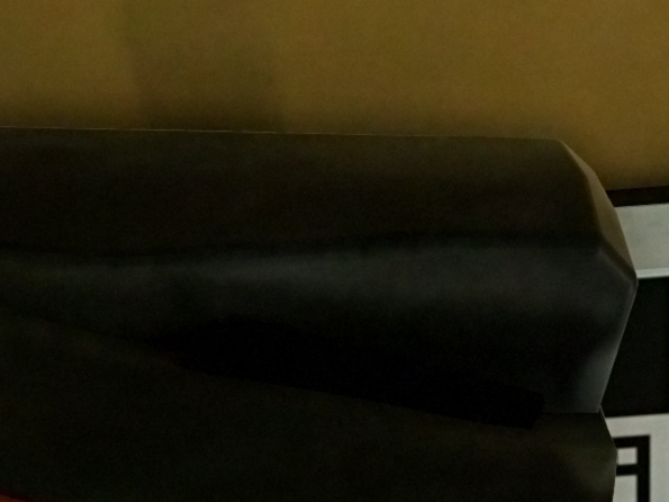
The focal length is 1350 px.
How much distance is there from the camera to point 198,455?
0.12 meters

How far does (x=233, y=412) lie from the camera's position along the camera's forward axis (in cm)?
12.1

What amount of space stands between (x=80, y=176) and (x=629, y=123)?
6.7 cm

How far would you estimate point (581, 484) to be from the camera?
0.12m

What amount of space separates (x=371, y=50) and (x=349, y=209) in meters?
0.04

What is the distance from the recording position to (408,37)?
16.0 cm

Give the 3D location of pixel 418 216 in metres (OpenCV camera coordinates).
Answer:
(0.008, -0.003, 0.126)

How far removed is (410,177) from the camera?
0.13 m

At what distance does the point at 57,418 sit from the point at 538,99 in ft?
0.24

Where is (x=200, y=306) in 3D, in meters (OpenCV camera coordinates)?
(-0.012, 0.005, 0.124)

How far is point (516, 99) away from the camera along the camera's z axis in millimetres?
163

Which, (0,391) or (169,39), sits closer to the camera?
(0,391)

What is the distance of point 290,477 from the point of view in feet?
0.40

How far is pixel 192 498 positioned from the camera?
0.404 ft

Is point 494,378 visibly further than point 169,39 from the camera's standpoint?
No

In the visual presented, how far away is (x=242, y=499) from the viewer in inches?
4.85

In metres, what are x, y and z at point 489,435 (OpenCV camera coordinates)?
(0.014, 0.017, 0.124)

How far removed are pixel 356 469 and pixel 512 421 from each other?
0.050ft

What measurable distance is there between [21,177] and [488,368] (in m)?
0.05

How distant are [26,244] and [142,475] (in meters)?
0.02
